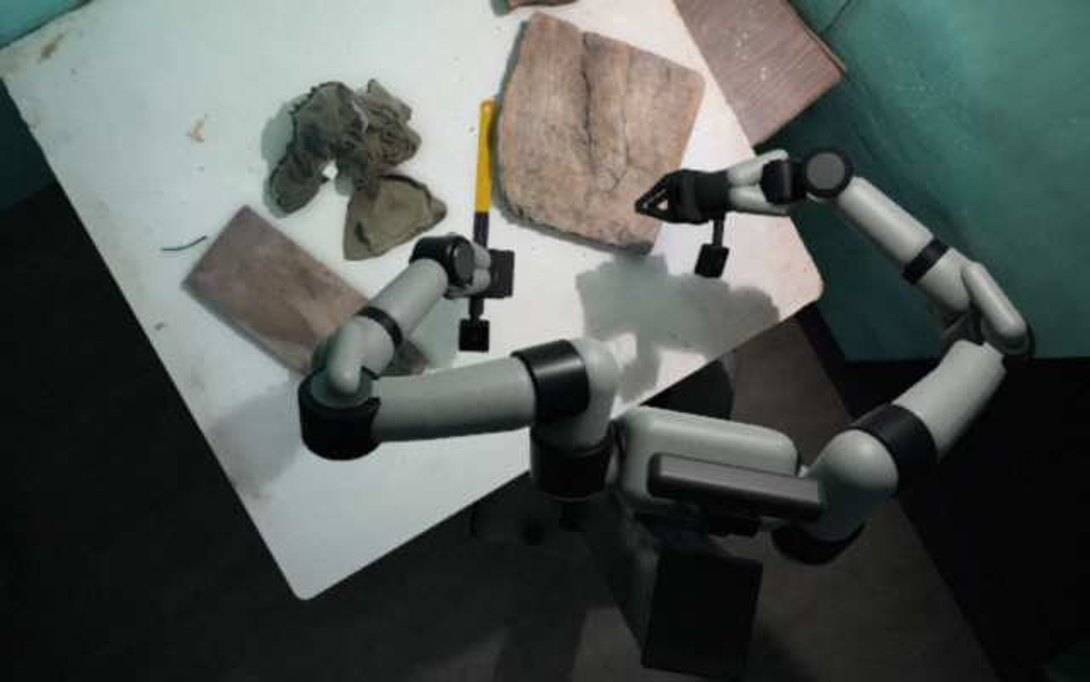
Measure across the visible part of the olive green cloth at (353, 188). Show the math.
Actual size ≈ 26.1 cm
Edges: (317, 87), (378, 257)
Size in the image = √((378 - 317)² + (257 - 87)²) = 181 px
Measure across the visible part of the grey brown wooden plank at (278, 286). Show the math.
Actual size ≈ 14.9 cm
Edges: (245, 330), (306, 251)
Size in the image = √((306 - 245)² + (330 - 251)²) = 100 px
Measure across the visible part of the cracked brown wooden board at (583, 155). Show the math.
Actual size ≈ 29.7 cm
Edges: (560, 229), (621, 41)
Size in the image = √((621 - 560)² + (229 - 41)²) = 198 px
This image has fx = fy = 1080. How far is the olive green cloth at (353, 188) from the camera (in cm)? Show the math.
Depth = focal length × actual size / size in the image = 1080 × 26.1 / 181 = 155.7 cm
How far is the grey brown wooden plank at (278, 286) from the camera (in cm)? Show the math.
Depth = focal length × actual size / size in the image = 1080 × 14.9 / 100 = 160.9 cm
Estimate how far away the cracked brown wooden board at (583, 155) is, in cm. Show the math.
Depth = focal length × actual size / size in the image = 1080 × 29.7 / 198 = 162.0 cm
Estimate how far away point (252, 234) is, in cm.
160.4
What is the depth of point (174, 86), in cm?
161.5
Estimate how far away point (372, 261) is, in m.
1.626
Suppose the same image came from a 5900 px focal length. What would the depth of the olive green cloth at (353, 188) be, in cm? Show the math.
Depth = focal length × actual size / size in the image = 5900 × 26.1 / 181 = 850.8 cm
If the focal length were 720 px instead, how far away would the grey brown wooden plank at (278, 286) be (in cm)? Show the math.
Depth = focal length × actual size / size in the image = 720 × 14.9 / 100 = 107.3 cm
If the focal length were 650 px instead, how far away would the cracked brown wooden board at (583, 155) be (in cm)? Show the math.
Depth = focal length × actual size / size in the image = 650 × 29.7 / 198 = 97.5 cm
